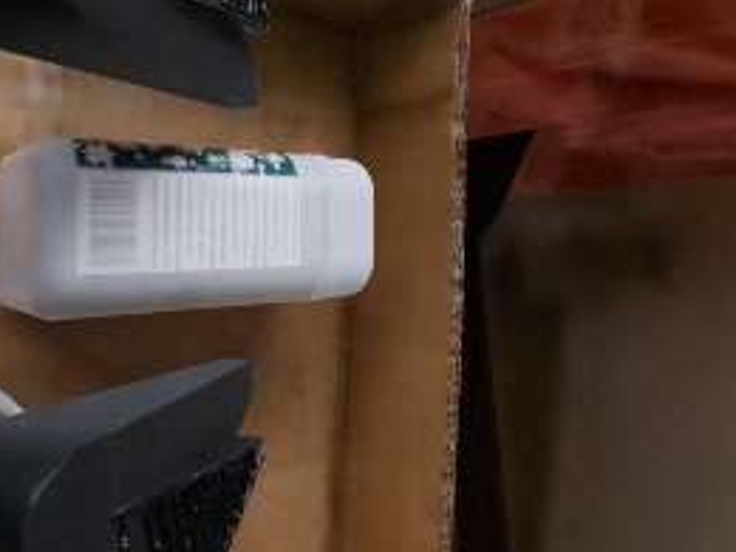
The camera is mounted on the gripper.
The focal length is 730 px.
> Compute the norm of the vector from the white plastic bottle at (x=242, y=222) to the point at (x=329, y=49).
[1] 17 mm
[2] 59 mm
[3] 32 mm
[4] 109 mm
[4]
> Camera-to-point at (x=174, y=168) range?
[1] 183 mm
[2] 101 mm
[1]
> At what distance from the camera does the white plastic bottle at (x=242, y=222) appear?
[1] 190 mm
[2] 40 mm
[3] 87 mm
[1]
> Pick the farther one: the point at (x=329, y=49) or the point at (x=86, y=434).
[1] the point at (x=329, y=49)
[2] the point at (x=86, y=434)
[1]
